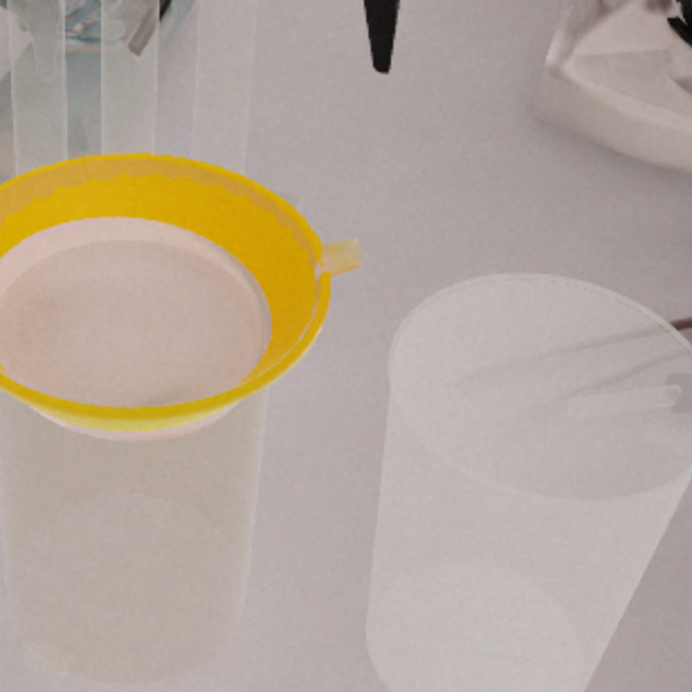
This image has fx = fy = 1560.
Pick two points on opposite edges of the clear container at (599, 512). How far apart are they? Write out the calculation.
Real span ~ 12.7 cm
Edges: (585, 689), (617, 292)
Span in pixels = sqrt((617 - 585)**2 + (689 - 292)**2) = 398 px
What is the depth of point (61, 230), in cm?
48.0
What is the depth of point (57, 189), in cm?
48.0
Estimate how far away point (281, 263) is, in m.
0.465
